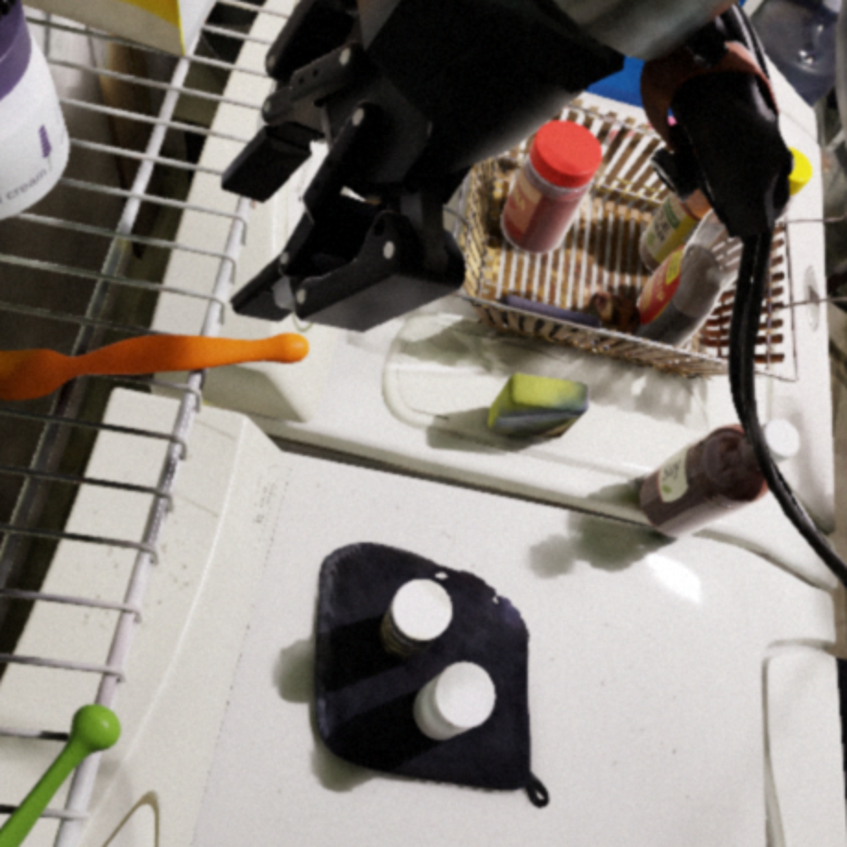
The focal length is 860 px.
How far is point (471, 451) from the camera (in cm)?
75.5
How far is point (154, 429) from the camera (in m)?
0.626
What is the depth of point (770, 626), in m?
0.774
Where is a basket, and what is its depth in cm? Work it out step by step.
Pixel: (482, 189)
Edge pixels: (571, 346), (630, 116)
Size in pixels = sqrt((630 - 571)^2 + (346 - 116)^2) = 237 px
True size ≈ 24.2 cm
Distance from the camera = focal length * true size / size in pixels = 860 * 24.2 / 237 = 87.8 cm
